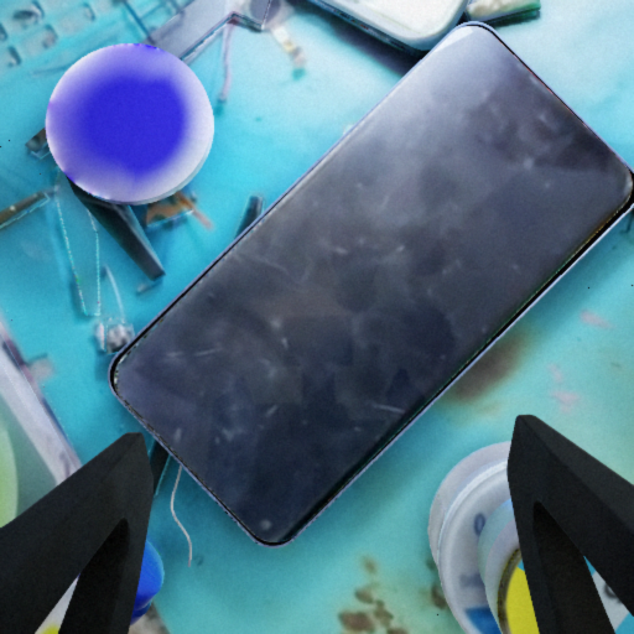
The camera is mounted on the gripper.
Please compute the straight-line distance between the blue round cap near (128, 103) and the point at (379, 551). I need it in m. Close to 0.157 metres.
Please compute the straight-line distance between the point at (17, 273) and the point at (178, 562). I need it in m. Close to 0.107 metres.
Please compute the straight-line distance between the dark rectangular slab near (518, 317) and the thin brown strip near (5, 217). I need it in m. Close to 0.165 metres.
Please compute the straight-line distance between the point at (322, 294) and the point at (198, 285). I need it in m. Close to 0.037 metres.
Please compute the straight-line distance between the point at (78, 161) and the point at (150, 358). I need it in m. Close to 0.062 metres.
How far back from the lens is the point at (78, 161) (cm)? Its depth is about 18.9 centimetres.
